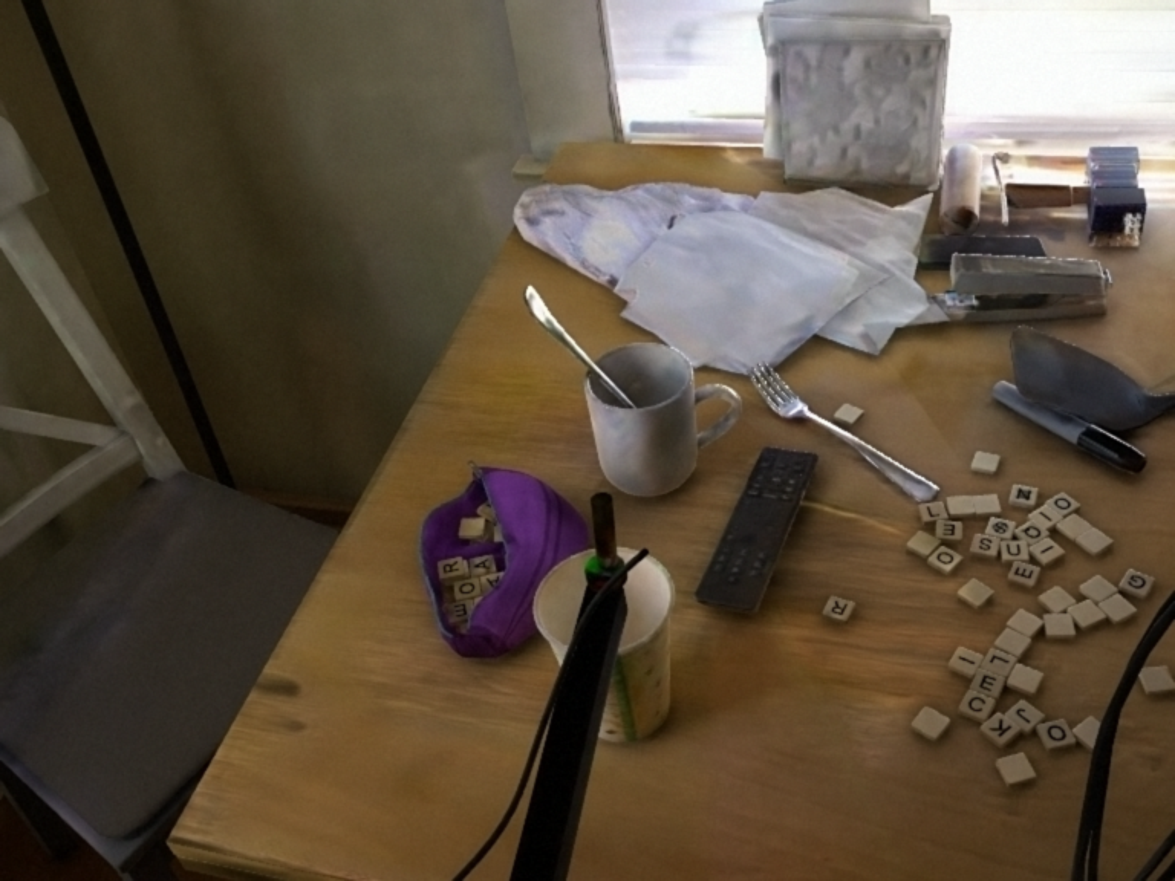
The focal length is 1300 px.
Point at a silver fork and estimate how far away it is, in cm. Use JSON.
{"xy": [903, 474], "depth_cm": 101.6}
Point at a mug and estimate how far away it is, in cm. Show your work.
Location: (664, 444)
Edges: (601, 465), (689, 363)
Apparent span = sqrt((689 - 601)^2 + (465 - 363)^2) = 135 px
True span ≈ 10.9 cm
Depth = focal length * true span / apparent span = 1300 * 10.9 / 135 = 105.0 cm
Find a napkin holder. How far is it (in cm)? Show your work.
Location: (878, 69)
Edges: (764, 95), (947, 95)
Apparent span = 947 - 764 = 183 px
True span ≈ 17.5 cm
Depth = focal length * true span / apparent span = 1300 * 17.5 / 183 = 124.3 cm
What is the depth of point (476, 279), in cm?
173.0
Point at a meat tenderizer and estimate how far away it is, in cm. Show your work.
Location: (1100, 190)
Edges: (1000, 196), (1145, 196)
Apparent span = 1145 - 1000 = 145 px
True span ≈ 12.6 cm
Depth = focal length * true span / apparent span = 1300 * 12.6 / 145 = 113.0 cm
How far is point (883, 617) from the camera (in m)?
0.92
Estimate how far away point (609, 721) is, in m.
0.85
